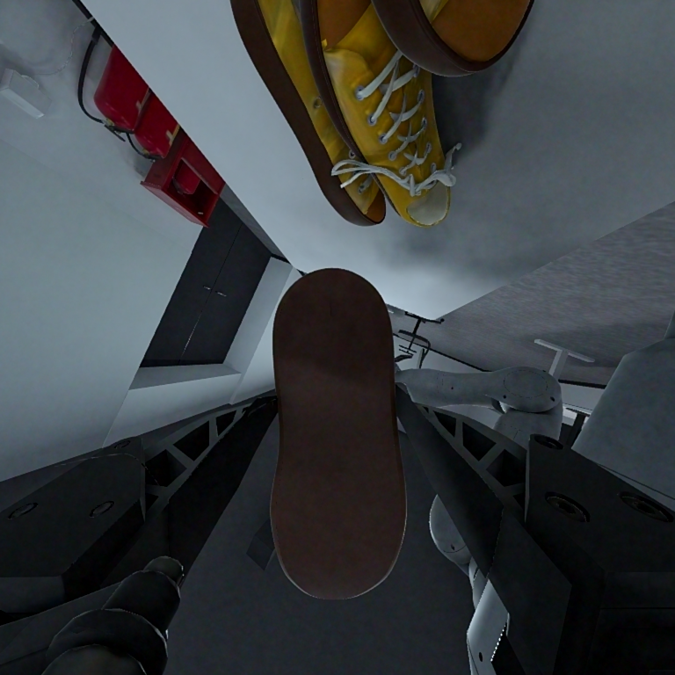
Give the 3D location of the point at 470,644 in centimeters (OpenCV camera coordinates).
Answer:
(14.9, 34.4, 22.1)

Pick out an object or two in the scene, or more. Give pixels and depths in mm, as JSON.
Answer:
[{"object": "fire extinguisher", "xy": [127, 85], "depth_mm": 993}, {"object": "sneaker", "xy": [359, 509], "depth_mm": 120}]

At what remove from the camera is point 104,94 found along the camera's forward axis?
3.157ft

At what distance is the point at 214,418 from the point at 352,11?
241mm

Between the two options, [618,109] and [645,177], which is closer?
[618,109]

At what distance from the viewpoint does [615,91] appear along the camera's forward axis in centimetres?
15.0

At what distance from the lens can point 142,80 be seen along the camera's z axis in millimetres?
1031

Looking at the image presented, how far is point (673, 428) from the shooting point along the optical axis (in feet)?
0.518

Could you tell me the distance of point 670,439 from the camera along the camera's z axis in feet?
0.515

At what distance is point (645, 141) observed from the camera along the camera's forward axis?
0.167 metres

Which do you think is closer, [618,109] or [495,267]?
[618,109]

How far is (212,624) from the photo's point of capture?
1085 mm

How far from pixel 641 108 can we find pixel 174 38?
0.476m

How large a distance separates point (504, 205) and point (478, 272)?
17.8 cm

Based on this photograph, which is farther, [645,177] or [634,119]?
[645,177]

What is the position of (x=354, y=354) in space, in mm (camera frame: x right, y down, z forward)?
(9, 9, 108)

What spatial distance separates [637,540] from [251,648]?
6.575 feet

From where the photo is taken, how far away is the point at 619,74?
0.468 ft
